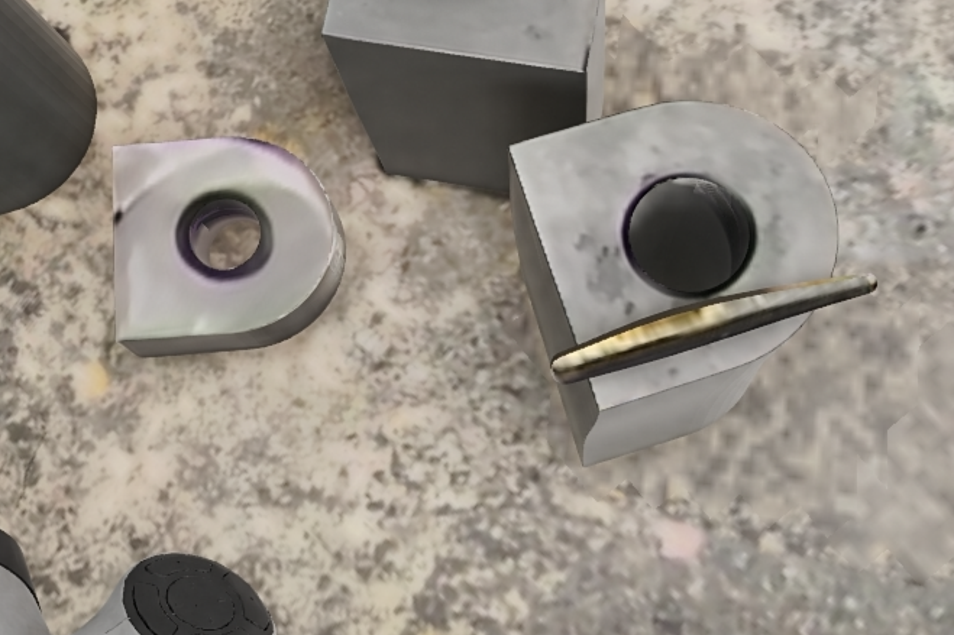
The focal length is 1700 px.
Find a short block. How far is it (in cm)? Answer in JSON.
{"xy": [190, 201], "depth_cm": 110.5}
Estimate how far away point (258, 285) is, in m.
1.090
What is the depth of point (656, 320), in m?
0.823
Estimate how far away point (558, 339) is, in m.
0.934
